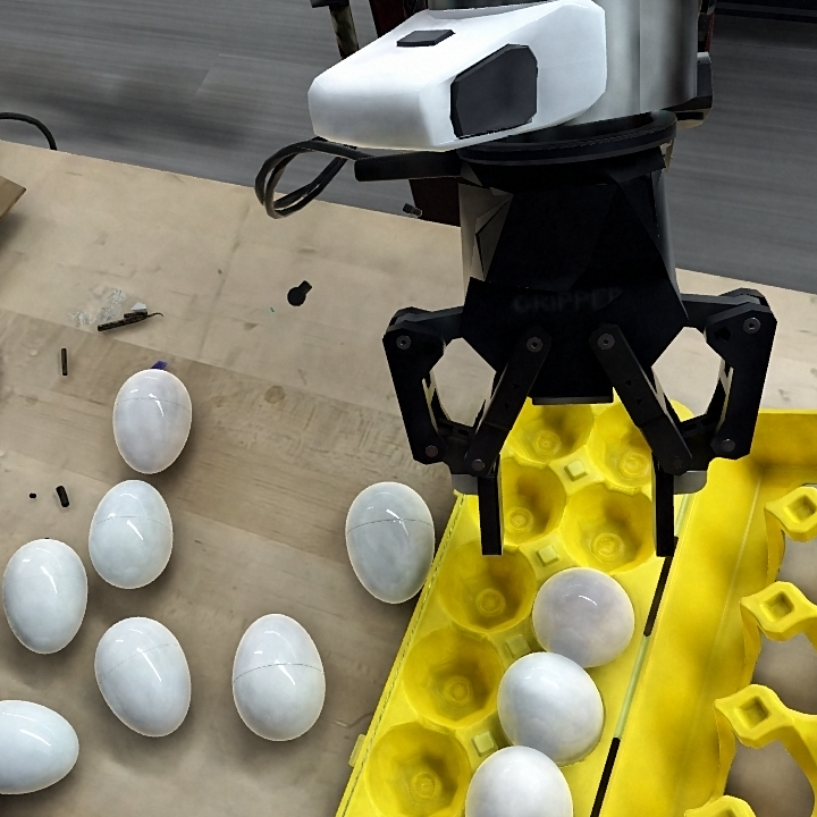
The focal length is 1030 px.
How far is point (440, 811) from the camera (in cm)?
46.9
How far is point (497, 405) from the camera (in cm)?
39.3
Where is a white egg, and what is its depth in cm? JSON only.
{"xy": [126, 531], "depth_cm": 54.3}
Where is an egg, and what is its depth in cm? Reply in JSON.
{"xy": [572, 625], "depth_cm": 44.6}
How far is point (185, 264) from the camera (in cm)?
68.1
